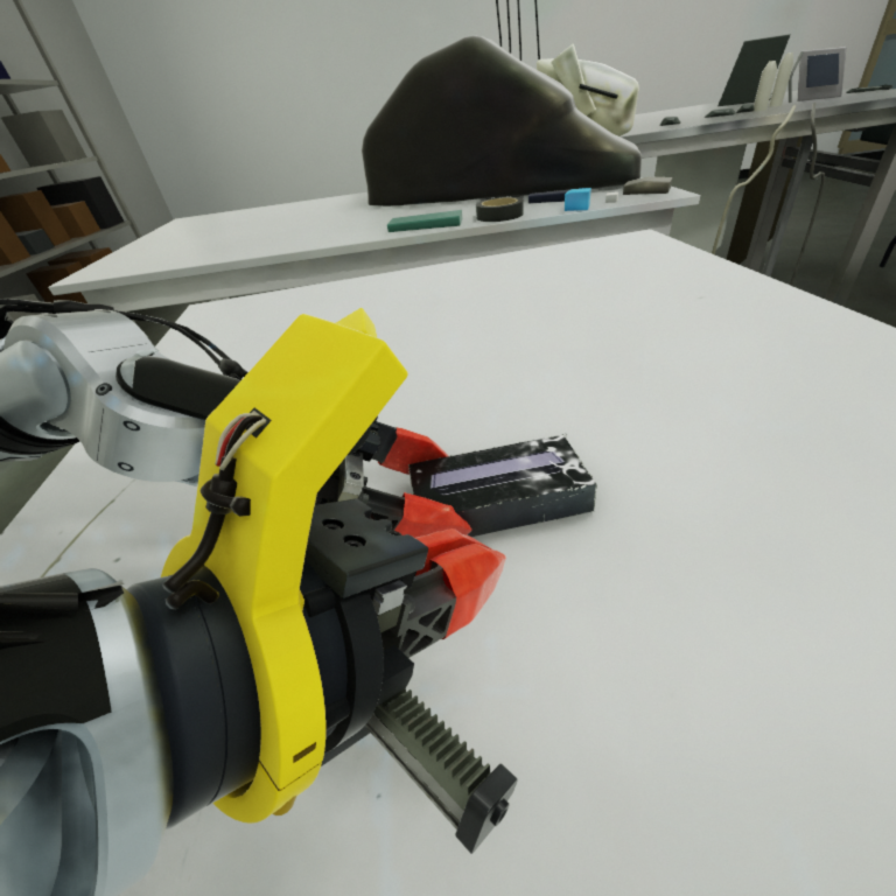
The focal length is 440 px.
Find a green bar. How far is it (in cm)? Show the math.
Pixel: (440, 218)
Endpoints: (387, 225), (461, 217)
Span in pixels = sqrt((461 - 387)^2 + (225 - 217)^2) = 74 px
Physical span: about 14.2 cm
Depth = focal length * physical span / span in pixels = 440 * 14.2 / 74 = 84.4 cm
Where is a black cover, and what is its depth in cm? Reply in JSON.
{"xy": [538, 134], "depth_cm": 88.6}
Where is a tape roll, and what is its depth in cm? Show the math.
Pixel: (494, 211)
Endpoints: (476, 209), (523, 209)
Span in pixels = 523 - 476 = 47 px
Physical span: about 8.9 cm
Depth = focal length * physical span / span in pixels = 440 * 8.9 / 47 = 83.3 cm
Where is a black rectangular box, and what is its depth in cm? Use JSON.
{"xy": [505, 501], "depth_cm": 26.9}
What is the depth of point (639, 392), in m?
0.388
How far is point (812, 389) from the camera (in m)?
0.365
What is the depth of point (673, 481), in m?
0.302
